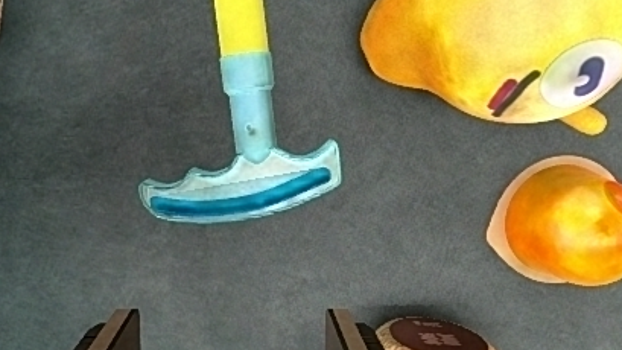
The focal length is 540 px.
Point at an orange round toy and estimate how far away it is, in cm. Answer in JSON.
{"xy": [571, 206], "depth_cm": 32.4}
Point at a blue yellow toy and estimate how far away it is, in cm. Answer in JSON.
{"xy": [256, 172], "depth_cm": 19.9}
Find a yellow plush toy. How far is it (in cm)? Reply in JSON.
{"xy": [540, 26], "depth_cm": 25.1}
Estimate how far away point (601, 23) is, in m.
0.245
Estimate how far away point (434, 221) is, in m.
0.371
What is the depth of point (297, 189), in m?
0.203
